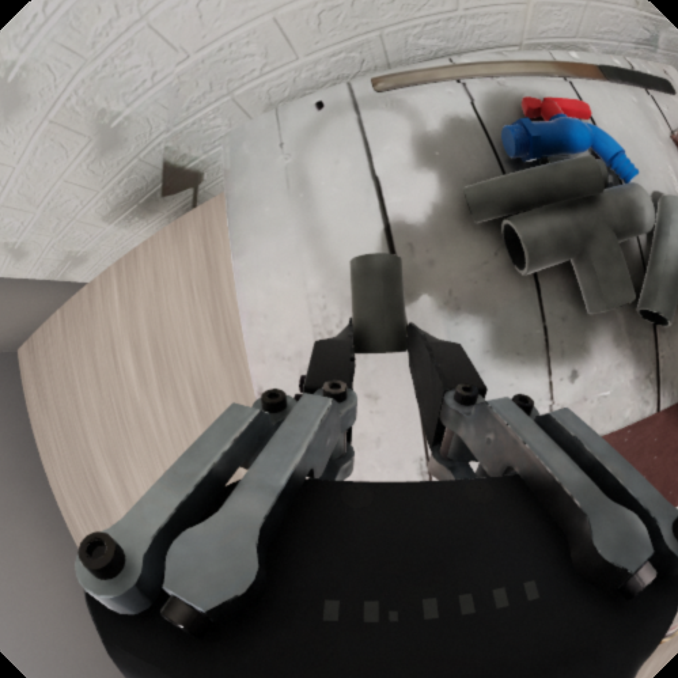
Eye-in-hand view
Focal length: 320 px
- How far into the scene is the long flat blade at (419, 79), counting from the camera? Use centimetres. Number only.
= 16.3
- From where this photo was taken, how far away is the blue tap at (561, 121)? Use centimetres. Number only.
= 12.2
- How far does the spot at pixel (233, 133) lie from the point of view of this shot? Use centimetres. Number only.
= 20.7
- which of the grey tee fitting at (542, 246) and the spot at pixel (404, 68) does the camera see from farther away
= spot at pixel (404, 68)
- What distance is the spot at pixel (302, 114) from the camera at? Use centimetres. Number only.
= 19.0
